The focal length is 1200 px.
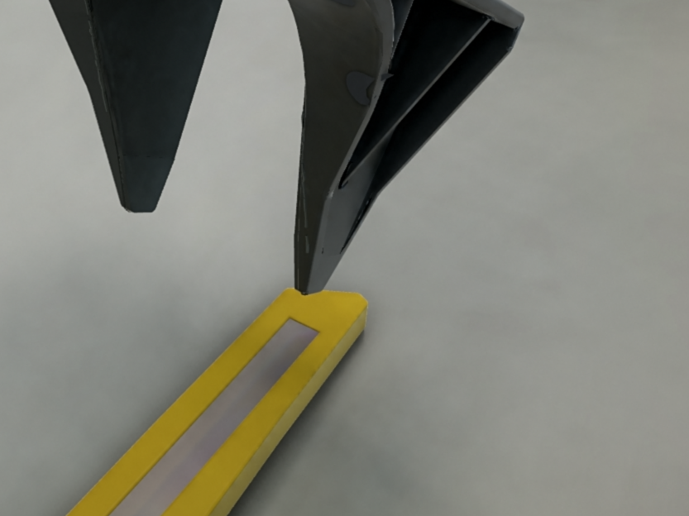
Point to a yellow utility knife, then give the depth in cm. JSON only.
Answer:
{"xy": [280, 348], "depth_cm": 32.0}

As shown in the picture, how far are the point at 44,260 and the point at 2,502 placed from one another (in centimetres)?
8.4

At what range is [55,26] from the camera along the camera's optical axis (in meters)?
0.440

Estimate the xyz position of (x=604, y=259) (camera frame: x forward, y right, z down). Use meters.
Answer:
(0.366, 0.080, 0.000)

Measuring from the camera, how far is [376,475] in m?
0.308

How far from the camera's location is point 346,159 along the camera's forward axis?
0.239 metres

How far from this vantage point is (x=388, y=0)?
189mm

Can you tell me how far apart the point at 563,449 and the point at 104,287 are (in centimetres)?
13.8

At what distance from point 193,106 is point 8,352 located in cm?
11.9

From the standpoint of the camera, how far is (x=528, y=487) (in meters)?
0.307

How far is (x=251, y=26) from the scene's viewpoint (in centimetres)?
44.5

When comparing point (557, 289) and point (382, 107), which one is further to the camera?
point (557, 289)

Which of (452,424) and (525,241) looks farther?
(525,241)

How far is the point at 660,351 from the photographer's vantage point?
34.1cm

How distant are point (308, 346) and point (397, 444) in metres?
0.035

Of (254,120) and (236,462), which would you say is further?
(254,120)

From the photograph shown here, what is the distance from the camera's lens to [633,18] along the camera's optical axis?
45.9cm

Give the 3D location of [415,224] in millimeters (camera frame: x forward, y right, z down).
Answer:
(374, 22, -10)
